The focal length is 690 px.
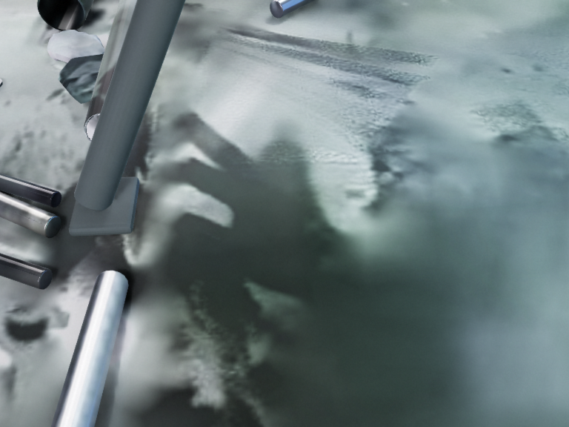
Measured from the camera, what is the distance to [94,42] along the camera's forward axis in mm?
485

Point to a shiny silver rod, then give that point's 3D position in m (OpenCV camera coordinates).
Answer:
(78, 385), at (-0.076, 0.063, 0.251)

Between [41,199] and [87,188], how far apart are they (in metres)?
0.033

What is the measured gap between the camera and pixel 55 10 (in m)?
0.526

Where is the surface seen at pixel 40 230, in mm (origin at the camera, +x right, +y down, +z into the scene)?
(-121, 8, 338)

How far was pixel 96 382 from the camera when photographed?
0.839ft

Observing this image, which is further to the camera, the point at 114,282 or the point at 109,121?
the point at 109,121

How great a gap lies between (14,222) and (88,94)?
10.9 cm

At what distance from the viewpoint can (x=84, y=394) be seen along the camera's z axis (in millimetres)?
248

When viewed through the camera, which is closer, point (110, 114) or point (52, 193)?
point (110, 114)

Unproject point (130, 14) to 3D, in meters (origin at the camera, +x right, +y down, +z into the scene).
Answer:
(-0.094, -0.121, 0.418)

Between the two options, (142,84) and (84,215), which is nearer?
(142,84)

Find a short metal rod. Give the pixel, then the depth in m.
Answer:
(3, 204), 0.347 m

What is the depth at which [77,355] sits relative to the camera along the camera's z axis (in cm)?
26.5

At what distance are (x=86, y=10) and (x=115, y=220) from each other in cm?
23.0

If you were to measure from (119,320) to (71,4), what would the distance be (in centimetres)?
34.0

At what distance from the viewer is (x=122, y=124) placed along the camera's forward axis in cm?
32.5

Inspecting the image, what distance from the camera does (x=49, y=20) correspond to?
514 millimetres

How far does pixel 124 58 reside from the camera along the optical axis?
0.311 metres
